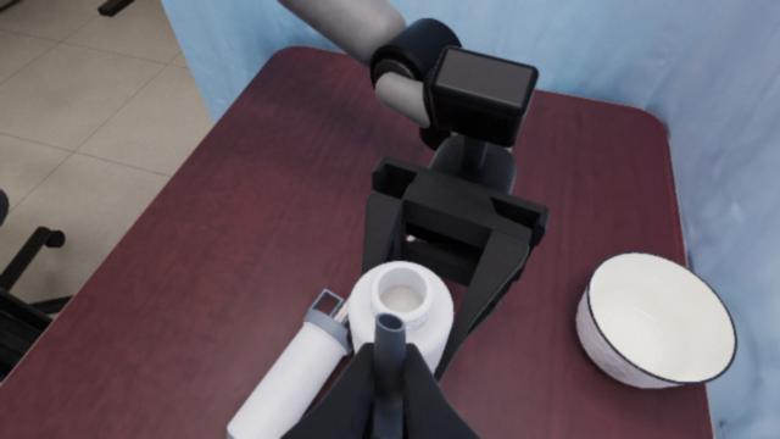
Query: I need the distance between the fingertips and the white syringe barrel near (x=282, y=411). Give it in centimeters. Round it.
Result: about 24 cm
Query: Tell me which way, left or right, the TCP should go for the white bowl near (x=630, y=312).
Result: right
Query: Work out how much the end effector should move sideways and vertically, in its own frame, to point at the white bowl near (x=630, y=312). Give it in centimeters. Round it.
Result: 23 cm right, 17 cm down
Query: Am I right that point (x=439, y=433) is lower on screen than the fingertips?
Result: yes
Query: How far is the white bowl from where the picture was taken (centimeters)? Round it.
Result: about 41 cm
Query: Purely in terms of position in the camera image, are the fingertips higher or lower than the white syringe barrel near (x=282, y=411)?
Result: higher
